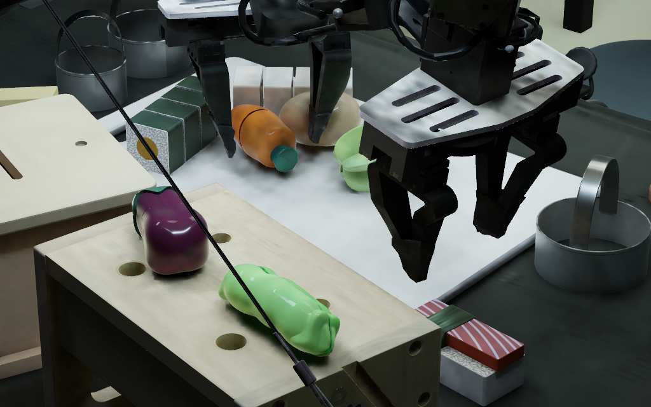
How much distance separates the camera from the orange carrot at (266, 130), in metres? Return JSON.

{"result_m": 1.44}

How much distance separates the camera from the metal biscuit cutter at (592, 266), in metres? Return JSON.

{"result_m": 1.31}

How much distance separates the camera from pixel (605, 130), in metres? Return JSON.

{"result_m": 1.53}

